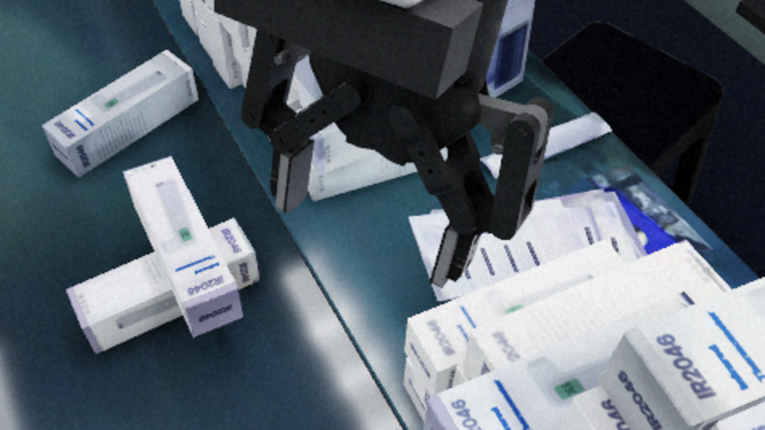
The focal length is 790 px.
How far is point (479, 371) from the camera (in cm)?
52.4
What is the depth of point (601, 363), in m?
0.443
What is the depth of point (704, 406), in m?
0.325
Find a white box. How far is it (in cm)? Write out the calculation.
Position in the image: (157, 211)
Opposite edges: (158, 255), (209, 232)
Apparent size = √((209 - 158)² + (255 - 232)²) = 56 px
True size ≈ 4.9 cm
Distance = focal length × true size / apparent size = 790 × 4.9 / 56 = 69.1 cm
